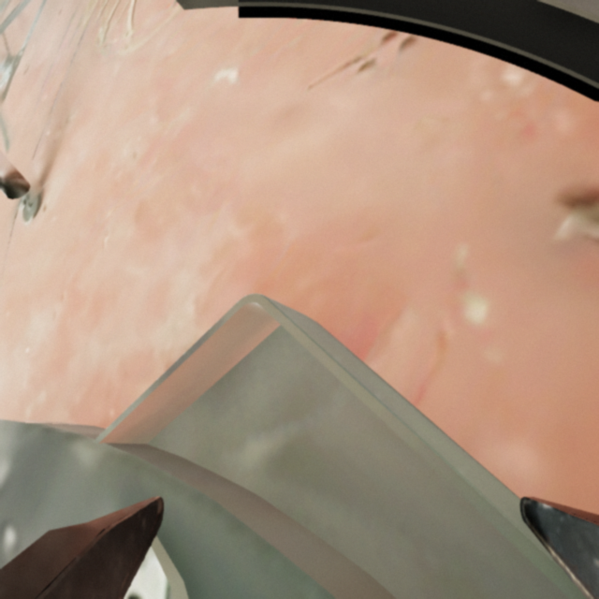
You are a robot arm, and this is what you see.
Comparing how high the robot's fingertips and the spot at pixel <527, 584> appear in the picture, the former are higher.
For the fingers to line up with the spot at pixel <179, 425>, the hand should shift 8.3 cm to the left.
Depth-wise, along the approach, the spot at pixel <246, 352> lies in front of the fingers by 8.5 cm.
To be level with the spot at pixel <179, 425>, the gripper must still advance 10.6 cm.
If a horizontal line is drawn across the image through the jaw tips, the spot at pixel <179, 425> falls above it.
